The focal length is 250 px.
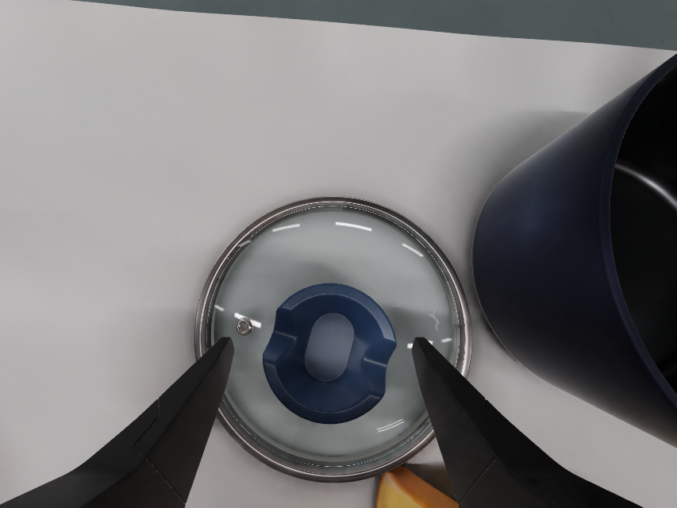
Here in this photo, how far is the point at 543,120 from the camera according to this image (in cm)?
18.9

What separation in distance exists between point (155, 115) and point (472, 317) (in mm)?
263

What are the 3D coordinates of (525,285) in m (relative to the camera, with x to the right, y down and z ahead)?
(0.085, 0.014, 0.119)

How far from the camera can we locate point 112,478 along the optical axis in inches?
2.29

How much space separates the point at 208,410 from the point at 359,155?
0.553ft

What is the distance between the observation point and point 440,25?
1.071 metres

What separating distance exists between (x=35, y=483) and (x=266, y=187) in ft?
0.756

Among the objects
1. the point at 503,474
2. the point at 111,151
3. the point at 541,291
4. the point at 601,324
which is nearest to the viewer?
the point at 503,474

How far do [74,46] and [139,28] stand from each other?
0.050 meters

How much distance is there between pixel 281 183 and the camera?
0.564 ft

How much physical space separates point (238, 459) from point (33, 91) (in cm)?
29.5

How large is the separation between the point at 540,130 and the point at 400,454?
237 millimetres

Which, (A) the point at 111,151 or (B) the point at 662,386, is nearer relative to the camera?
(B) the point at 662,386

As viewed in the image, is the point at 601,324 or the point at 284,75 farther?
the point at 284,75

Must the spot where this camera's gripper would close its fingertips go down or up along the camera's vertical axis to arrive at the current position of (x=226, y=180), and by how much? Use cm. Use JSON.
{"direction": "up", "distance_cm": 9.5}

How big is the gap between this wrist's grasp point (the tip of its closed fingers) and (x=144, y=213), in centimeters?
15.2

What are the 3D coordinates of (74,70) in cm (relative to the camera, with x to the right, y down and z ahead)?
(-19.8, -13.7, 17.4)

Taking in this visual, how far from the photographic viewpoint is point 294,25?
0.617 ft

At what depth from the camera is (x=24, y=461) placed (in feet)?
0.462

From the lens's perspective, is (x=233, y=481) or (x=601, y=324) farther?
(x=233, y=481)

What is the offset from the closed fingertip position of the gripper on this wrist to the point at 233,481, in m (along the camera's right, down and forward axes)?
(-0.056, 0.095, 0.029)

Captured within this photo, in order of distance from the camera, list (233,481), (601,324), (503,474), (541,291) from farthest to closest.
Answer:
(233,481) → (541,291) → (601,324) → (503,474)

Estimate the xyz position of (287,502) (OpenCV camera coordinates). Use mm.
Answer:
(-32, 149, 148)

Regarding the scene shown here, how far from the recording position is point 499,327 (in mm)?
149

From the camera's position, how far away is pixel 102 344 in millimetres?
152

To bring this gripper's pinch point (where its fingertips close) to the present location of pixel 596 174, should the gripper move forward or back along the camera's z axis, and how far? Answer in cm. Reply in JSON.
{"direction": "back", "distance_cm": 2.8}

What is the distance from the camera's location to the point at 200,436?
90 millimetres
